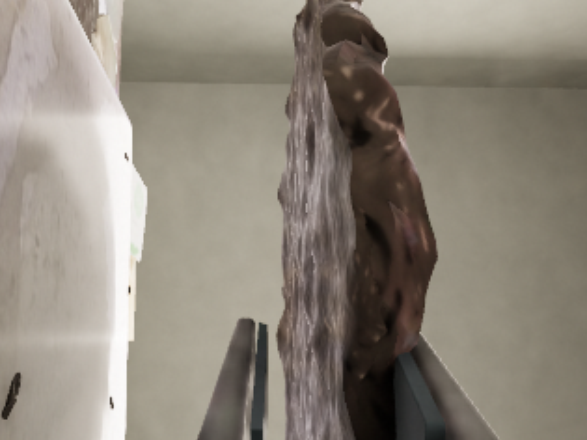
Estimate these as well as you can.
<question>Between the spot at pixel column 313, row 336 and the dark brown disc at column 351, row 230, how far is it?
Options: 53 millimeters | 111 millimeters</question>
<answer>53 millimeters</answer>
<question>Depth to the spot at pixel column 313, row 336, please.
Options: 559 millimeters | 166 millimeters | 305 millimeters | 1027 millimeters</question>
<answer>166 millimeters</answer>
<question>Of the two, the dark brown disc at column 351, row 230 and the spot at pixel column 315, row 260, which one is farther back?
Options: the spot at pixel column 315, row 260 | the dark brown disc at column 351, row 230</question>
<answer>the spot at pixel column 315, row 260</answer>
